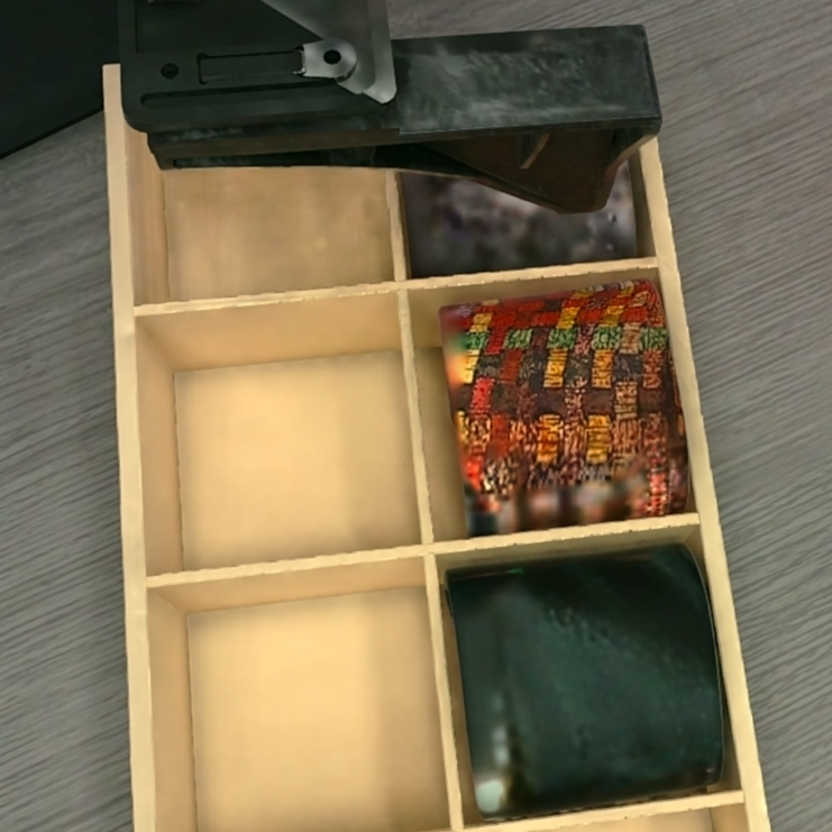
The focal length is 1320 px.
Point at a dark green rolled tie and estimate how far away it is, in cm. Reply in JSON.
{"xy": [604, 706], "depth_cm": 34.5}
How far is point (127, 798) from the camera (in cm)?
38.7
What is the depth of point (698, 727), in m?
0.349
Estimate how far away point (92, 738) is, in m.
0.391
